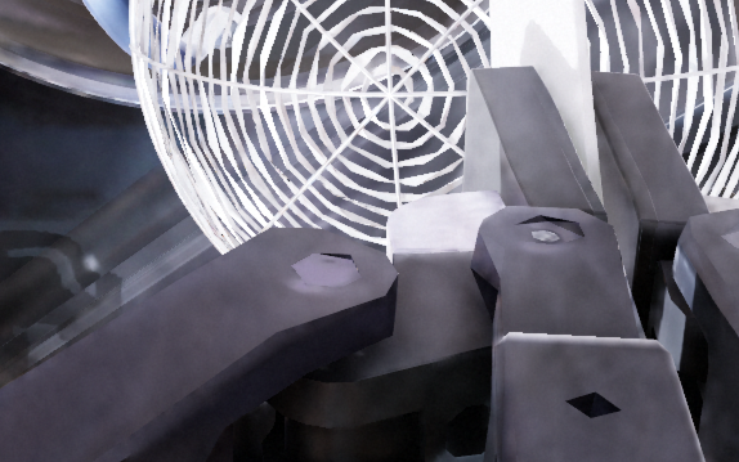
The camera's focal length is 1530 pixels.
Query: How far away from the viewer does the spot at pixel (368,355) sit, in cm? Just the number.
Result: 12
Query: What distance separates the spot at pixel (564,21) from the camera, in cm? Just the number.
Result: 16
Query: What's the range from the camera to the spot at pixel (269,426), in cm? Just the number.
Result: 13
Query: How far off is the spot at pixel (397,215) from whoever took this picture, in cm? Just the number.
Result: 14
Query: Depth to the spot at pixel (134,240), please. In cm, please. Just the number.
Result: 79
